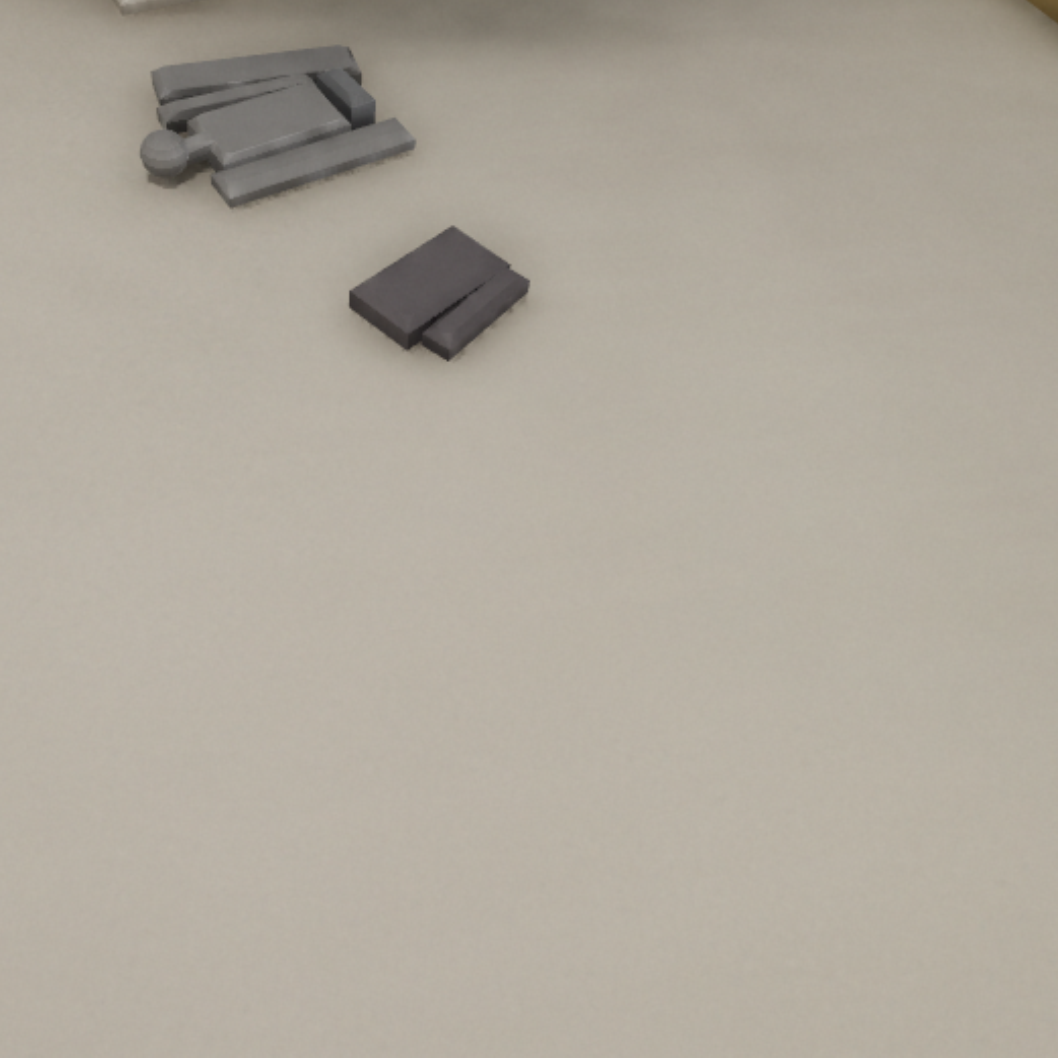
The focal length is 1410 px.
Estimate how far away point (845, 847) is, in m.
0.159
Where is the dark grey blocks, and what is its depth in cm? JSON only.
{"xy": [439, 305], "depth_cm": 20.4}
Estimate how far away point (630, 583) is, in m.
0.180
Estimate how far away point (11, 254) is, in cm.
20.8
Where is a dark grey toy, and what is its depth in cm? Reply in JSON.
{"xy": [291, 133], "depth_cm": 22.6}
